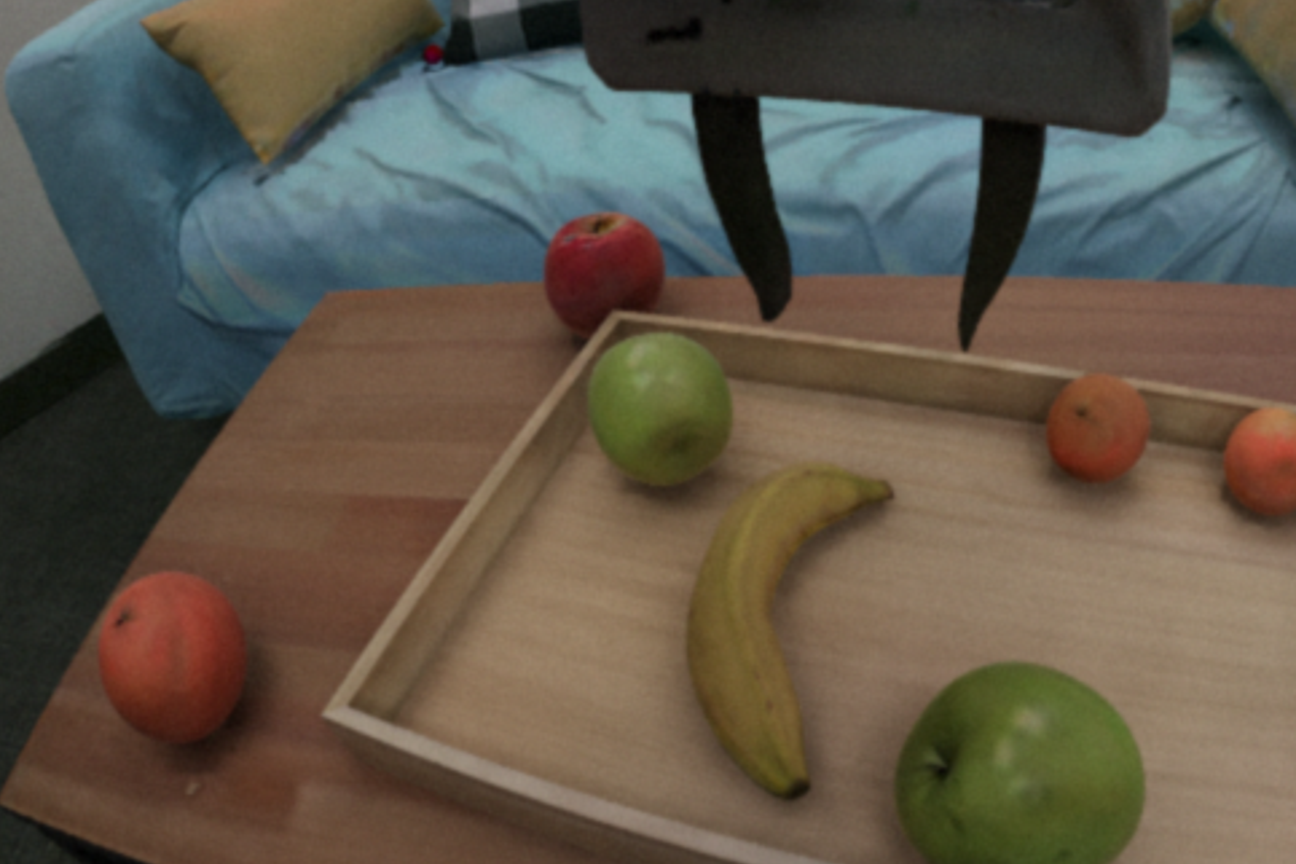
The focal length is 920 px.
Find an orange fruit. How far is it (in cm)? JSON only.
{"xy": [1096, 430], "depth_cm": 41.5}
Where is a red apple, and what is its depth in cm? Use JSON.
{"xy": [626, 253], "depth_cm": 52.6}
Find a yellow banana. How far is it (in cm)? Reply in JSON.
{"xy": [749, 546], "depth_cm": 38.2}
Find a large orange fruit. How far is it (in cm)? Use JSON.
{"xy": [151, 629], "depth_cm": 32.4}
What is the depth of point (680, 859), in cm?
29.3
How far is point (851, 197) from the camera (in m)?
0.802
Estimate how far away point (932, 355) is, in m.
0.474
